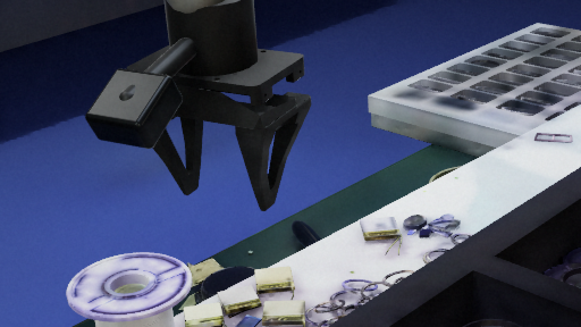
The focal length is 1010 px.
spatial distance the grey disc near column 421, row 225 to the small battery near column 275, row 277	11cm
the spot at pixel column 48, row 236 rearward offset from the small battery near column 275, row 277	184cm
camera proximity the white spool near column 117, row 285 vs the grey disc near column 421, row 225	the white spool
